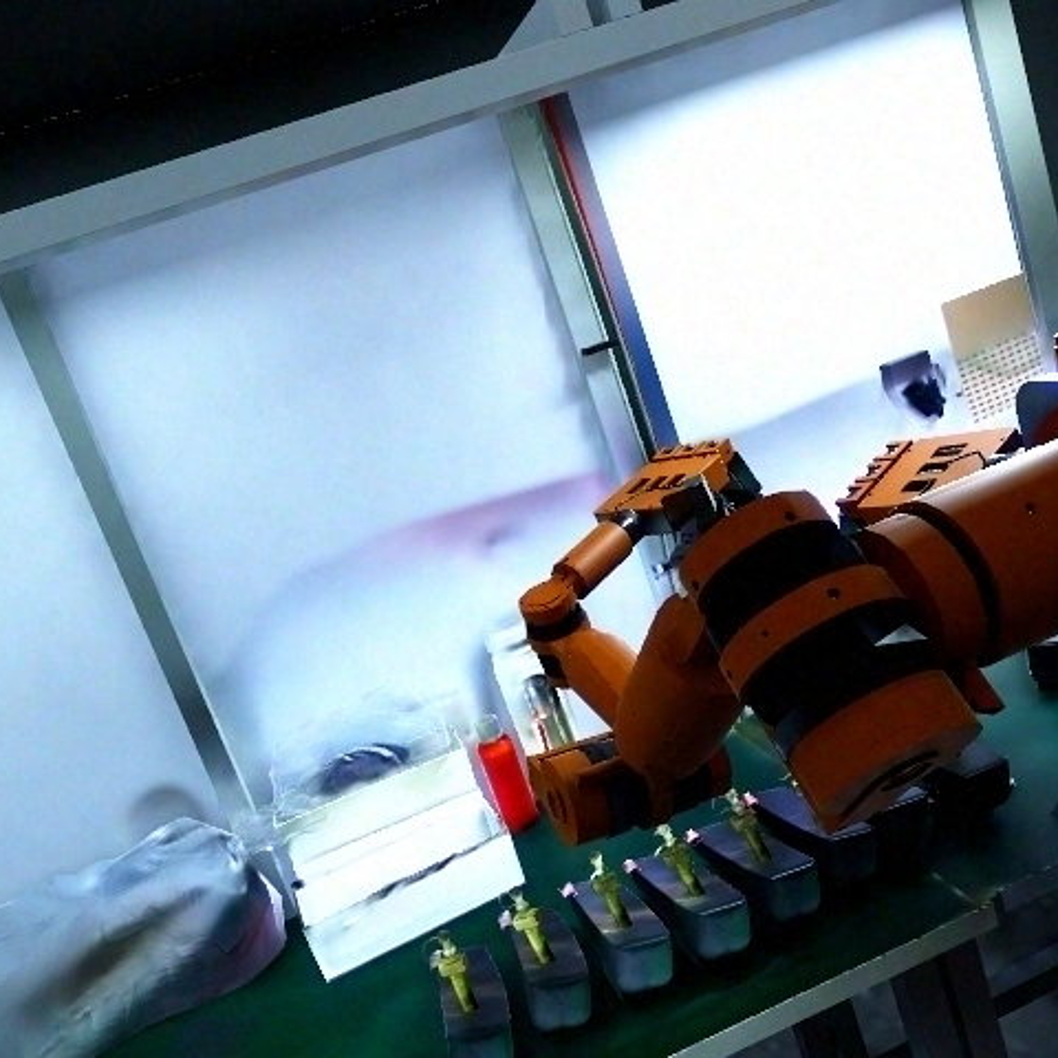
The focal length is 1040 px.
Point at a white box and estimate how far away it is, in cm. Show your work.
Position in the image: (360, 937)
Opposite edges: (304, 936), (509, 834)
Span in pixels = sqrt((509 - 304)^2 + (936 - 834)^2) = 229 px
Actual span ≈ 25.8 cm
Distance from the camera = focal length * actual span / span in pixels = 1040 * 25.8 / 229 = 117.2 cm
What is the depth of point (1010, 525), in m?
0.55
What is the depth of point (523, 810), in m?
1.36
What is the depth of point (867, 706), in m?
0.51
